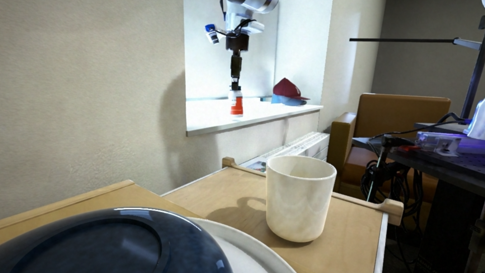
Determine whether the white mug is wider than 40mm.
[A] No [B] Yes
Answer: [B] Yes
How far does the camera sit from the black cord at pixel 453,121?
[A] 646mm [B] 1298mm [C] 322mm [D] 2607mm
Answer: [A] 646mm
Work out how far the white mug is from the camera's viewpoint.
[A] 192mm [B] 392mm [C] 274mm [D] 561mm
Answer: [C] 274mm
The white mug — how long is it?
[A] 123mm [B] 213mm
Answer: [A] 123mm
